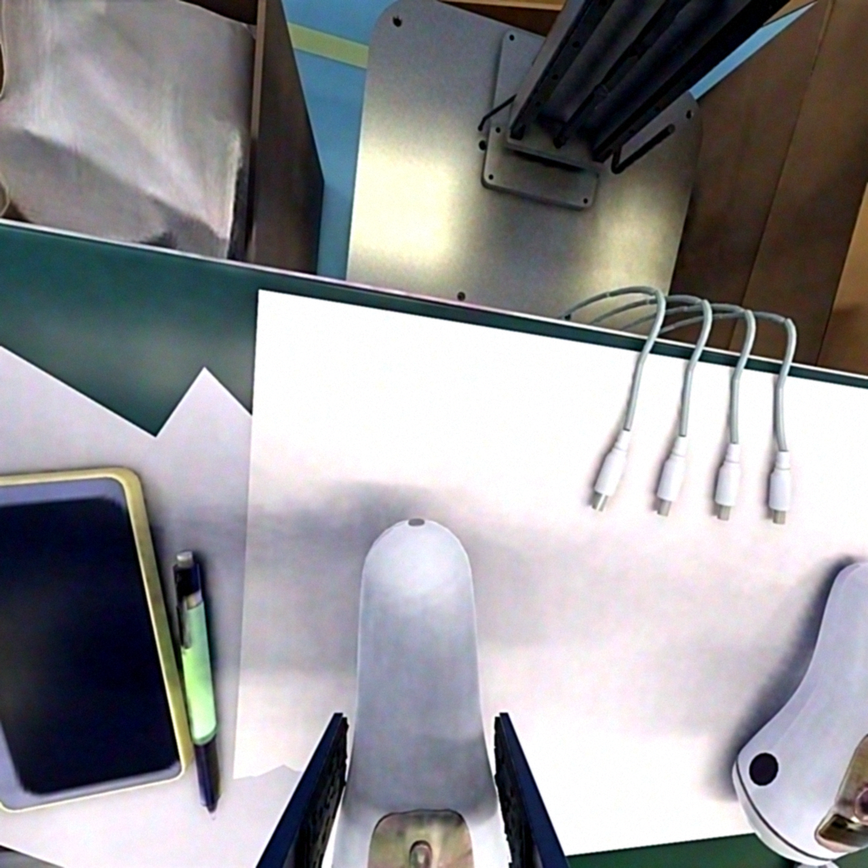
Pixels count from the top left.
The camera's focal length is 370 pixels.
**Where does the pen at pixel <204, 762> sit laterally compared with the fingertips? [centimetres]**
11.0 centimeters left

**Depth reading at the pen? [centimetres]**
18.8 centimeters

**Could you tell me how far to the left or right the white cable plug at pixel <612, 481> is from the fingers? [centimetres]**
10.0 centimeters right

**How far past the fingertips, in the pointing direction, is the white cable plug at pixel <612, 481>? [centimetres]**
3.0 centimeters

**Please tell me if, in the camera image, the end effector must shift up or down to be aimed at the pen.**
down

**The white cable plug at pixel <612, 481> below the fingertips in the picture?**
no

